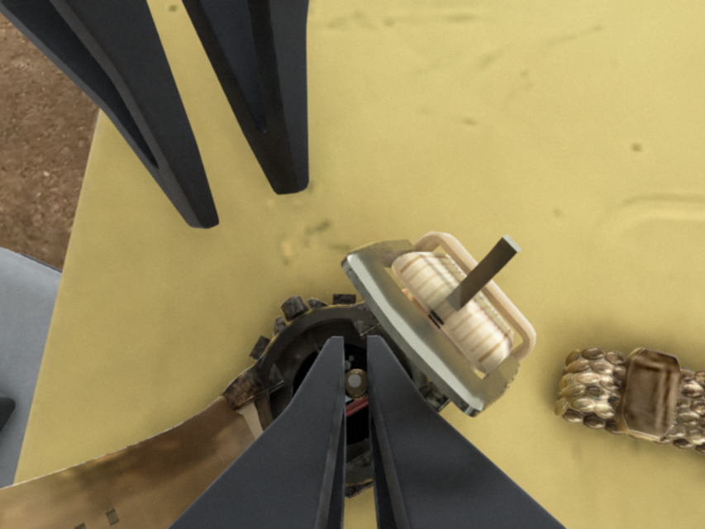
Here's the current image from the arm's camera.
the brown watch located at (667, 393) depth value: 12.7 cm
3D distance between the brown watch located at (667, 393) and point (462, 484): 9.2 cm
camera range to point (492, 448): 13.3 cm
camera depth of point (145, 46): 8.5 cm
